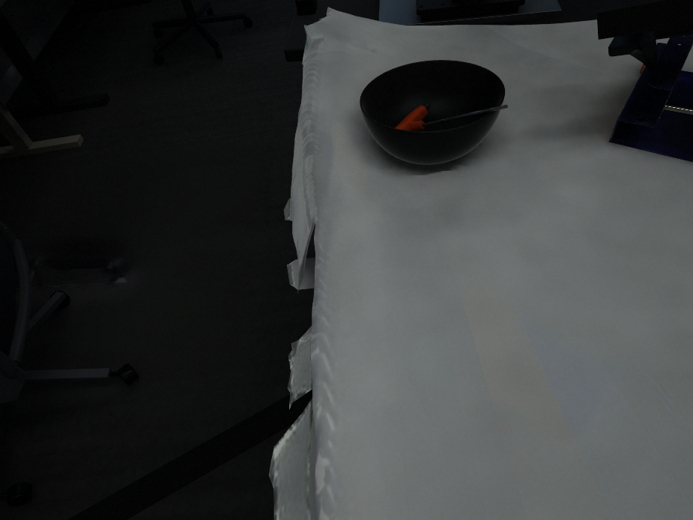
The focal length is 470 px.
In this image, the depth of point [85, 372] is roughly 54.5 in.
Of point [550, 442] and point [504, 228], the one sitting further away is point [504, 228].
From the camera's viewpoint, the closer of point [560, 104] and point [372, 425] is point [372, 425].
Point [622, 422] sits 14.9 in from the camera.
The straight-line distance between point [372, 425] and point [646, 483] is 8.0 in.
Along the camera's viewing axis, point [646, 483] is 13.8 in out.
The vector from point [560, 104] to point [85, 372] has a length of 55.2 in.
